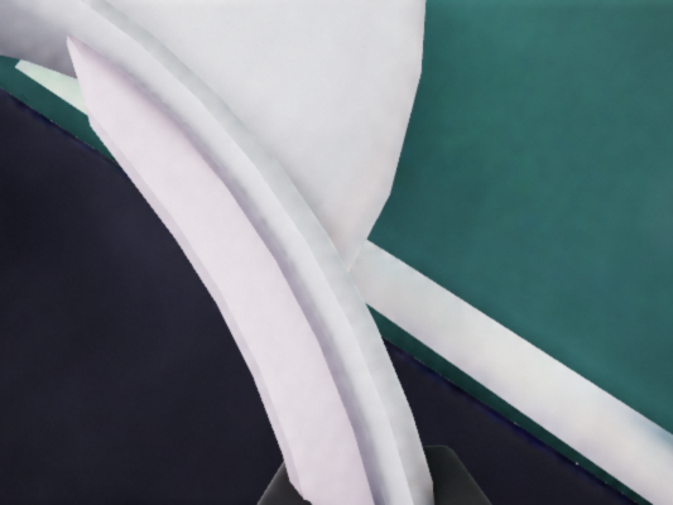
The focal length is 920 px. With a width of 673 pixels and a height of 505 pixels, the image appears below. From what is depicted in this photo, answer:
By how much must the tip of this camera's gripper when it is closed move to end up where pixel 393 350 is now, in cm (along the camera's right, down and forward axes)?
(0.6, -1.1, 5.4)

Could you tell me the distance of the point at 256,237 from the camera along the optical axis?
98mm

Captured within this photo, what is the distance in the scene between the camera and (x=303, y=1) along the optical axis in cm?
10.9

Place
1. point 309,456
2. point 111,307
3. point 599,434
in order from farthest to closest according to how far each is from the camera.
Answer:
point 111,307, point 599,434, point 309,456

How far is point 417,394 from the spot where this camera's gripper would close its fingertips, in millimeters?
53

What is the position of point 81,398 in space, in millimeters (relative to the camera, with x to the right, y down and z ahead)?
(-50, 29, 180)

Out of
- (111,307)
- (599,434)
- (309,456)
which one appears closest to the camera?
(309,456)

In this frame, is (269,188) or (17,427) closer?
(269,188)

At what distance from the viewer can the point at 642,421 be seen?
0.153m

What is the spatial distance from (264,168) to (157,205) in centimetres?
1.3

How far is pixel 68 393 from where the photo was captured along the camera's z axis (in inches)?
7.12

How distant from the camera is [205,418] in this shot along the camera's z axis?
17.3 centimetres

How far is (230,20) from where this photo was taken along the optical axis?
10.6 centimetres

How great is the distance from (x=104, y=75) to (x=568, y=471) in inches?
3.95

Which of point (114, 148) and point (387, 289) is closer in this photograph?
point (114, 148)

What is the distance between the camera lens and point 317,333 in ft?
0.319

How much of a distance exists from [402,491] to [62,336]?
111mm

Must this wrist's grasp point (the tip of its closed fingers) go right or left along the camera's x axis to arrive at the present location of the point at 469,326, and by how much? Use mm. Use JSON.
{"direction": "right", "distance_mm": 19}

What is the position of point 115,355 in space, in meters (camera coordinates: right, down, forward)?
(-0.043, 0.020, 0.180)

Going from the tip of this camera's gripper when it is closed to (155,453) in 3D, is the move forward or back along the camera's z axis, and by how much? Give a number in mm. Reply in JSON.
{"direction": "forward", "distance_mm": 62}

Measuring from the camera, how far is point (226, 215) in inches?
3.86

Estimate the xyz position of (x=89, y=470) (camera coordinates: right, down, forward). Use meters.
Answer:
(-0.048, 0.042, 0.177)

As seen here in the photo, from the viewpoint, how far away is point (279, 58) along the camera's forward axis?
0.346ft

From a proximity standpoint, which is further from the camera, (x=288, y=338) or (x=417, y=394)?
(x=417, y=394)

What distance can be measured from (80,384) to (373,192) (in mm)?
95

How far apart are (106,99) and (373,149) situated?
31 mm
